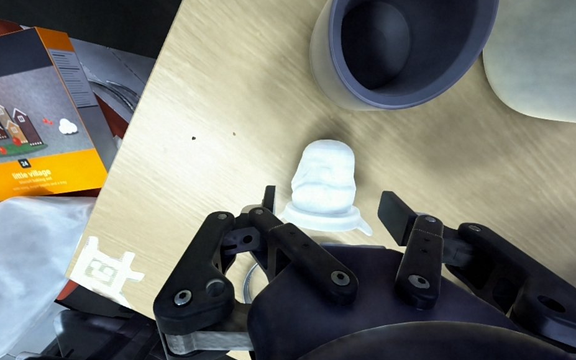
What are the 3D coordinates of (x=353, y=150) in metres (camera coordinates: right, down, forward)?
(0.067, -0.030, 0.225)

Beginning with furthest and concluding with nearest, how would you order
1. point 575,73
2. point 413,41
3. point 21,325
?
1. point 21,325
2. point 413,41
3. point 575,73

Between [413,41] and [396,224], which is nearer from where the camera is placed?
[396,224]

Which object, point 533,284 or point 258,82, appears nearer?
point 533,284

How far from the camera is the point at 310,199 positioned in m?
0.187

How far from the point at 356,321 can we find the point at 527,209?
11.97 inches

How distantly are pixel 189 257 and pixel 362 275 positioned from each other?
6.5cm

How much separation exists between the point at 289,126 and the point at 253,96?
1.75 inches

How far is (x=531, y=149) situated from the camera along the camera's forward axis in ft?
0.730

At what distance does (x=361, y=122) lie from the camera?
0.215 metres

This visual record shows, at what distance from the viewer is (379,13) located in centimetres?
17.4

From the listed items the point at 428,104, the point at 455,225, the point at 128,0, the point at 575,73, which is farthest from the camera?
the point at 128,0

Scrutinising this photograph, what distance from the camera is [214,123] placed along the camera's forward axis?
217 millimetres

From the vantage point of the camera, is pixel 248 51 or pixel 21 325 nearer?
pixel 248 51

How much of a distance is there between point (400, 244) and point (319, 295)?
0.271 feet

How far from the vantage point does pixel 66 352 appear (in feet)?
2.925

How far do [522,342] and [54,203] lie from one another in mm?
624

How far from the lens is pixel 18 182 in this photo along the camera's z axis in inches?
15.64

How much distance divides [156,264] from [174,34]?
0.273 m

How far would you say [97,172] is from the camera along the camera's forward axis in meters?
0.384

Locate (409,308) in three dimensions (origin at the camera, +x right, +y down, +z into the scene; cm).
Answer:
(3.8, 4.0, 6.8)

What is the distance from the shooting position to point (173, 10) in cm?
79.9

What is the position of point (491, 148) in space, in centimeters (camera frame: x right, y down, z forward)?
(20.1, -3.1, 22.3)
